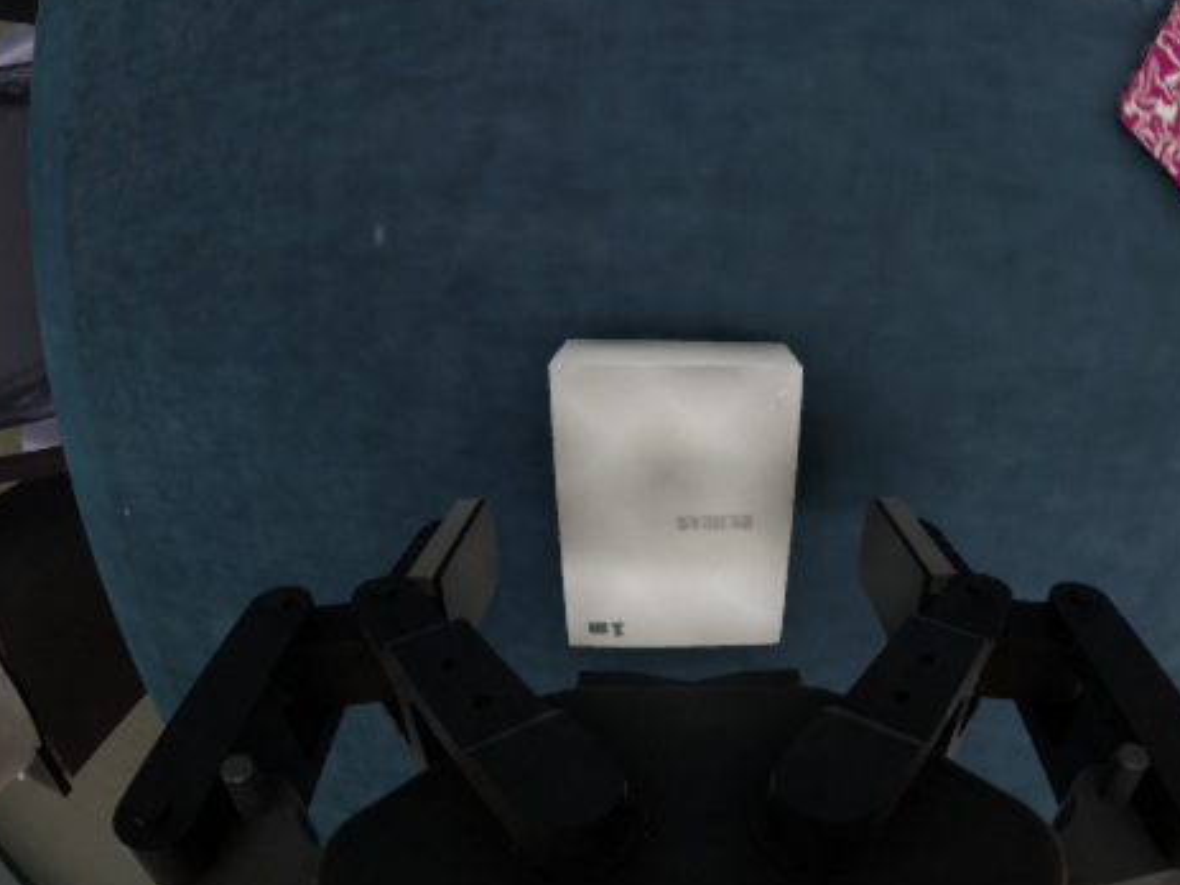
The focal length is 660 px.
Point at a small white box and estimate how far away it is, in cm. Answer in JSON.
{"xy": [658, 475], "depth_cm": 14.6}
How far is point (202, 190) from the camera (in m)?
0.151
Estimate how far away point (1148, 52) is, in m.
0.132
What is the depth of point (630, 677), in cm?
8.6
